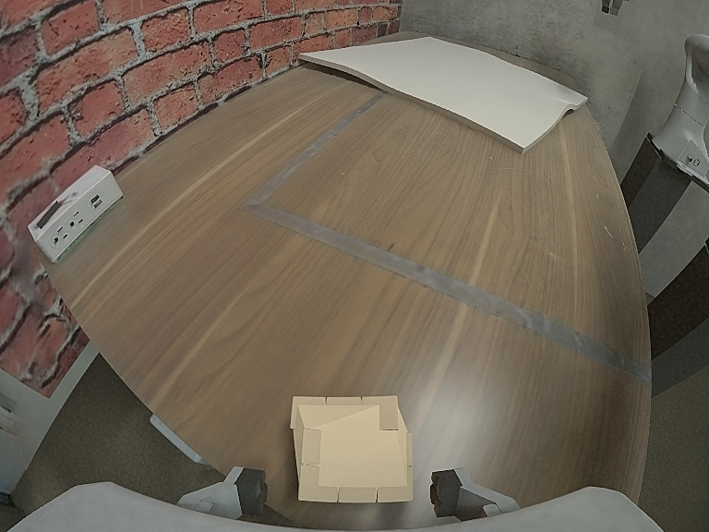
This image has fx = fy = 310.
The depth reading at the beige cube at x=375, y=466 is 12.7 centimeters.
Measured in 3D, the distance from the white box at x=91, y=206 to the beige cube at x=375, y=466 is 43.2 centimeters.
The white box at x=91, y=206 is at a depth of 30.5 centimeters.
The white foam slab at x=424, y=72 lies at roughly 61.5 centimeters from the camera.
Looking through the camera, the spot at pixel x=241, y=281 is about 26.6 centimeters away.
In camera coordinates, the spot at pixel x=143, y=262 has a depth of 27.8 centimeters.
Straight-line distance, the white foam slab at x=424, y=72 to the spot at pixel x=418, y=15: 76.8 centimeters.
